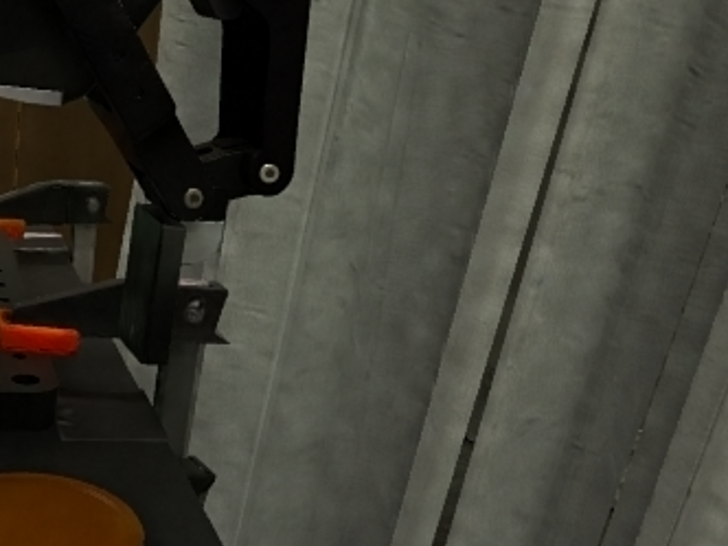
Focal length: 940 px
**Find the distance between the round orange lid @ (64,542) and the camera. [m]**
0.262 m

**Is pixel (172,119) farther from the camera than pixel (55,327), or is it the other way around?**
pixel (55,327)

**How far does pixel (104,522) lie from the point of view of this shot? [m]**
0.278 m

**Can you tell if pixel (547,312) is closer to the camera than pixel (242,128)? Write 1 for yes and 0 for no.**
0

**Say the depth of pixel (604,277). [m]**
0.780 m

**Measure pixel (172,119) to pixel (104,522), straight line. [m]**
0.133 m

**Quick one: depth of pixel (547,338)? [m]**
0.777 m

